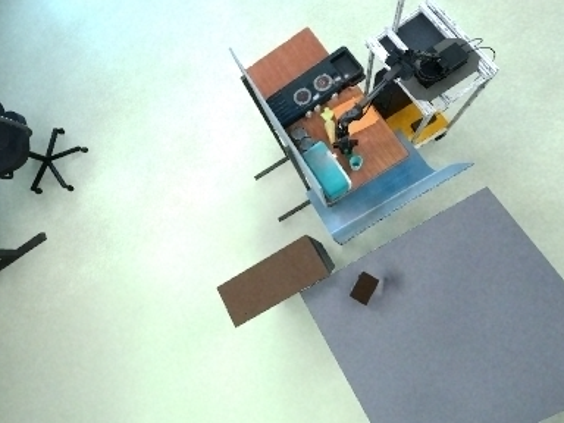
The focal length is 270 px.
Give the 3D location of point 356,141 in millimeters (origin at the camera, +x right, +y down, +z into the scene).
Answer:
(307, -290, 1137)

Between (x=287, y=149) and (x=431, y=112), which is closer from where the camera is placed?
(x=287, y=149)

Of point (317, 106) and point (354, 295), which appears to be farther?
point (317, 106)

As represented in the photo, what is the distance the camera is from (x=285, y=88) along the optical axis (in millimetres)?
1321

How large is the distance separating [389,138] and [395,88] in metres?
0.438

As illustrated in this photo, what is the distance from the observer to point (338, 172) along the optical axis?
108.9 centimetres

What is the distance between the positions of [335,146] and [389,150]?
0.247 meters

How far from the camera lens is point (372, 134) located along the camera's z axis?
123.9cm

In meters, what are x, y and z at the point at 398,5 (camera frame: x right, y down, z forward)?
(0.491, -0.867, 1.155)

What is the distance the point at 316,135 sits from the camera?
1296 mm

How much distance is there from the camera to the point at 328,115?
1283 millimetres

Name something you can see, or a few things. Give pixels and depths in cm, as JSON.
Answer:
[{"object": "brown box", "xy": [362, 288], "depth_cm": 105.1}, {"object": "black toy stove", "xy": [291, 107], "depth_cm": 129.9}]

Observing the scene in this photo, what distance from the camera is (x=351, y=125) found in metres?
1.260

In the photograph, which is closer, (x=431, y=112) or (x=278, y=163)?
(x=431, y=112)

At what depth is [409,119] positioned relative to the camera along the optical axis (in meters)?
1.725

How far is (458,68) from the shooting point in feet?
3.856

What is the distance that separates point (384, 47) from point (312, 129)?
1.730 feet

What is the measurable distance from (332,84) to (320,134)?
23.3cm
